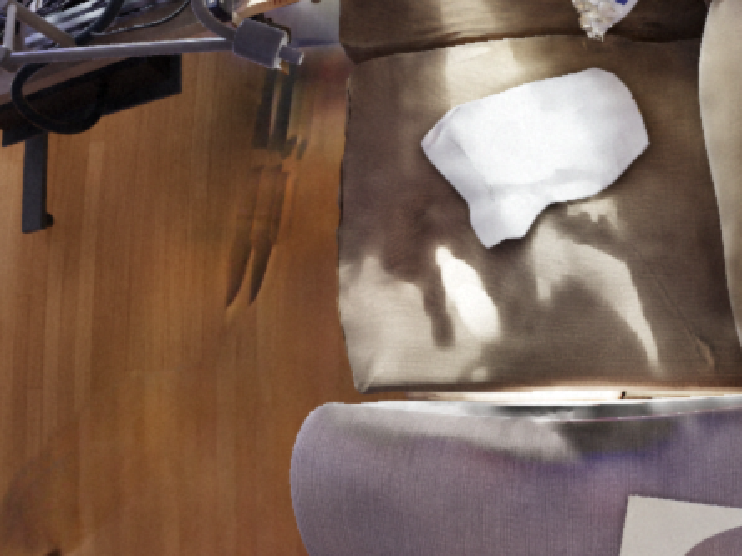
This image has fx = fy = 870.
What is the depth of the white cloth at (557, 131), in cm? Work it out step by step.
Real size ≈ 30.1 cm
Endpoints: (456, 190), (629, 90)
Size in the image = √((629 − 456)² + (190 − 90)²) = 200 px
Depth = focal length × real size ÷ size in the image = 870 × 30.1 ÷ 200 = 130.9 cm
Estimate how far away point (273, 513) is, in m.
1.747
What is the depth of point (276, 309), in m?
1.875
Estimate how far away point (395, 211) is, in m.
1.340
